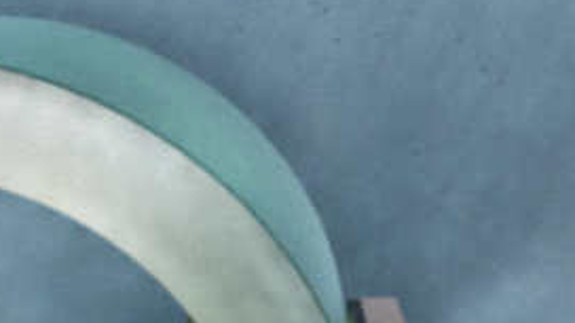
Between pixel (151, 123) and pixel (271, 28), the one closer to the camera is pixel (151, 123).
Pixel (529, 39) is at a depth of 0.164 m.
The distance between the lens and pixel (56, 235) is 0.171 m.
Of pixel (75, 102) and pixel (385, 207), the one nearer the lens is pixel (75, 102).
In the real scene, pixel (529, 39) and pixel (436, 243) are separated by 0.036 m, point to point.
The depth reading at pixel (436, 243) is 0.171 m.
